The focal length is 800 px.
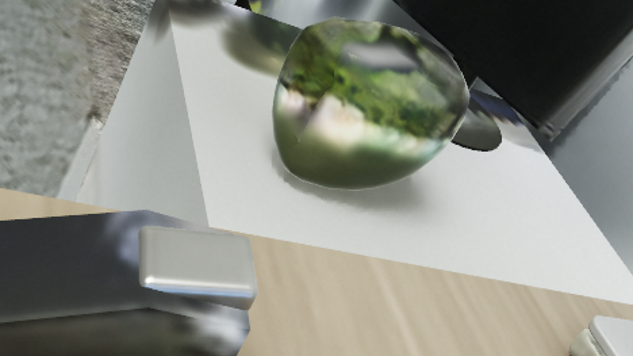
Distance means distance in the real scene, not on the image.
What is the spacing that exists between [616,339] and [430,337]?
7.2 centimetres

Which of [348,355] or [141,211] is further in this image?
[348,355]

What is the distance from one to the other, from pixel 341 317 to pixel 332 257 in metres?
0.03

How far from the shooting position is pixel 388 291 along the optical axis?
0.892 feet

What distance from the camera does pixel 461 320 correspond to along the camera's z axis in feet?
0.92

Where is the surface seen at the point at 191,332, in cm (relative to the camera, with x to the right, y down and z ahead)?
(-2.6, 3.2, 16.7)

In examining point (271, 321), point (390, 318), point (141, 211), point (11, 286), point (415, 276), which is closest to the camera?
point (11, 286)

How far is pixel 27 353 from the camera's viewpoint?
0.524 feet

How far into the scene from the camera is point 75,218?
0.18m

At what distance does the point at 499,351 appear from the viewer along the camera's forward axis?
275 mm

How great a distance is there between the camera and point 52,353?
0.16 metres

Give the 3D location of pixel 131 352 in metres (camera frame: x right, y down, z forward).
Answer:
(-0.038, 0.036, 0.166)

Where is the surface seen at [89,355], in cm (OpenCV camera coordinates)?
(-4.6, 3.6, 16.4)

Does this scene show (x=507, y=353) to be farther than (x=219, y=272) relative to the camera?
Yes

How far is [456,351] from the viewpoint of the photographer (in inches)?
10.36

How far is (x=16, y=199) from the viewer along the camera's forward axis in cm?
22.4

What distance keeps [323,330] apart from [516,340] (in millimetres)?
83

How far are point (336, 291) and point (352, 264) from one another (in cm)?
1.9

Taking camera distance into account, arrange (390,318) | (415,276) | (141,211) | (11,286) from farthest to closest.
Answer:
(415,276) > (390,318) > (141,211) > (11,286)

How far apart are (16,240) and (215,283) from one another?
0.140ft

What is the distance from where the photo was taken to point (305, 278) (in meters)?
0.26
